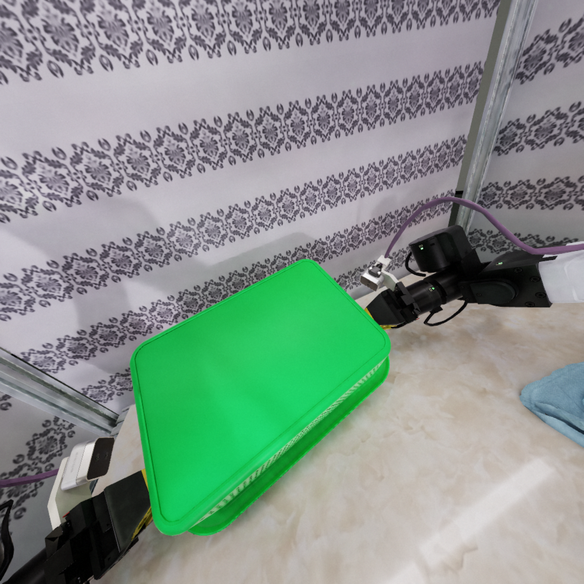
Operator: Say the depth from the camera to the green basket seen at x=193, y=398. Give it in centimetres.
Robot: about 19.9 cm
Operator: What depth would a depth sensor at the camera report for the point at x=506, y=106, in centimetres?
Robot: about 42.2 cm
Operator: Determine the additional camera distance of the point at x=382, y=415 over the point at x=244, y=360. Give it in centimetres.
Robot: about 8.9 cm
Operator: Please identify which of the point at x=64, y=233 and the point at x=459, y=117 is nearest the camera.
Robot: the point at x=64, y=233
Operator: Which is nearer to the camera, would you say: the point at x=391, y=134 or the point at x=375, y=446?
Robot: the point at x=375, y=446
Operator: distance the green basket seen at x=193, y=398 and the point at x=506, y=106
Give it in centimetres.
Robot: about 89.2 cm
